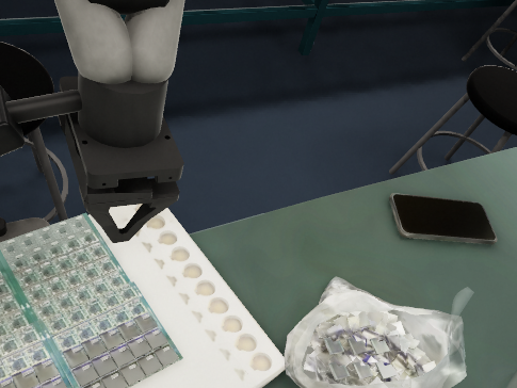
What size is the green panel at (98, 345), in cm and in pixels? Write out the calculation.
Real span: about 10.6 cm
Edges: (61, 366), (155, 315)
Apparent span = sqrt((155 - 61)^2 + (366 - 315)^2) = 107 px
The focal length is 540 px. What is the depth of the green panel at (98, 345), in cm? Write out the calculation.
Depth = focal length * real span / apparent span = 540 * 10.6 / 107 = 53.5 cm
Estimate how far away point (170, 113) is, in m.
1.89
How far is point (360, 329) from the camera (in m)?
0.65
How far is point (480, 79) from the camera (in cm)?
167.6
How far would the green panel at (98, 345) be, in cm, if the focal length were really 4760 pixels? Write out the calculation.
Depth = focal length * real span / apparent span = 4760 * 10.6 / 107 = 471.6 cm
